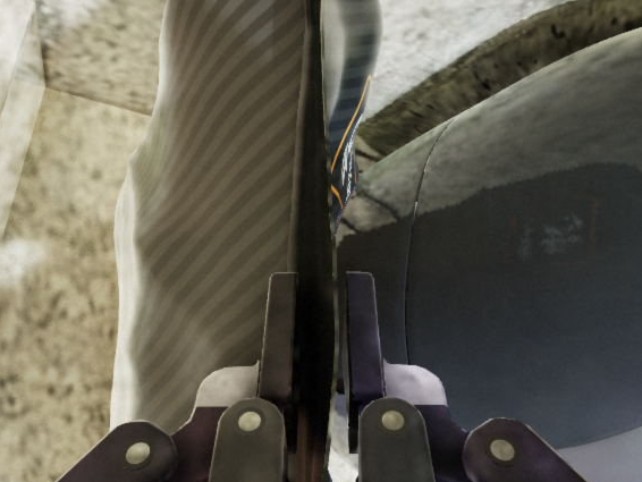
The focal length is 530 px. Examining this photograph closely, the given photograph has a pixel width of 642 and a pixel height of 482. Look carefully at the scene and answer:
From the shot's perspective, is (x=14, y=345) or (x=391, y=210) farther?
(x=14, y=345)

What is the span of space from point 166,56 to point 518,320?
184 millimetres

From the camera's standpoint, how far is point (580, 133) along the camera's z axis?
22.6 cm

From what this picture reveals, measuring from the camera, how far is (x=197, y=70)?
19.2 cm

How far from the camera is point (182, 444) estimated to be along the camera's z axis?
0.10 m

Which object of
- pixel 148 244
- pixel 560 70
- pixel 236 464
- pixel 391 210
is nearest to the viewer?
pixel 236 464

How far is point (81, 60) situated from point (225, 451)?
36.2 centimetres

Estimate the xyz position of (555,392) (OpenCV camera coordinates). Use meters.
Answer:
(0.095, 0.061, 0.215)

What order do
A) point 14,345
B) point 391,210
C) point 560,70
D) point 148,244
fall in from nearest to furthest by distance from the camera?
point 148,244
point 560,70
point 391,210
point 14,345

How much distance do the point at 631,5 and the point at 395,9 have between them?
12.3 centimetres

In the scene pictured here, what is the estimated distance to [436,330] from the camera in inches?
10.75

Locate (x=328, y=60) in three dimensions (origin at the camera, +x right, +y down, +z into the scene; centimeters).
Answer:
(0.3, -6.2, 18.2)

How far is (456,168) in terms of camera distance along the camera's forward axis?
0.964 feet

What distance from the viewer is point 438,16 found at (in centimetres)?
29.9

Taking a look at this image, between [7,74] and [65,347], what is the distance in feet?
0.61

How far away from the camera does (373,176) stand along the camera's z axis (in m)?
0.39

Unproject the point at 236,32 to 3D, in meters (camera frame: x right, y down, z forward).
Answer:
(-0.029, -0.073, 0.184)

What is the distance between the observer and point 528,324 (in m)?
0.23

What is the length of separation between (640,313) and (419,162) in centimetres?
17.4

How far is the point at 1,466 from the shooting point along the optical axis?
13.63 inches

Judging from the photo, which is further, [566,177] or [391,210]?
[391,210]

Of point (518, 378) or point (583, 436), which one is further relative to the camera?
point (518, 378)

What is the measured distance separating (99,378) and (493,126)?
31.3 cm
